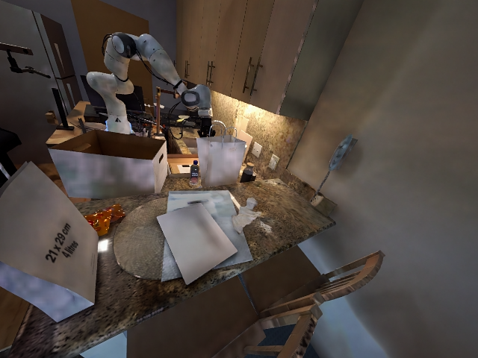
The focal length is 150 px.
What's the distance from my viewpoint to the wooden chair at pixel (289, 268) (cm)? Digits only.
85.5
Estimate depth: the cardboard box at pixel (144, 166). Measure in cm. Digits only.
72.3
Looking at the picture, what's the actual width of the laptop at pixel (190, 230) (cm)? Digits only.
19.8
